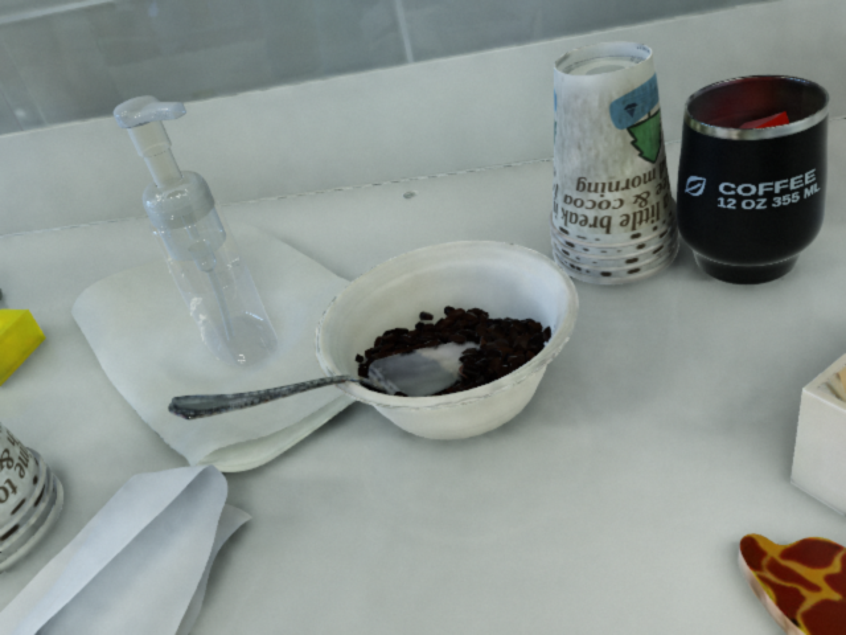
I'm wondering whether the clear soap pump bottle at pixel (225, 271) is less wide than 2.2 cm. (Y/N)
N
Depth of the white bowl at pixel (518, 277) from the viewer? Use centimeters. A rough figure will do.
48
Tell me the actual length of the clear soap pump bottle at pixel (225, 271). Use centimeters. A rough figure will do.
11
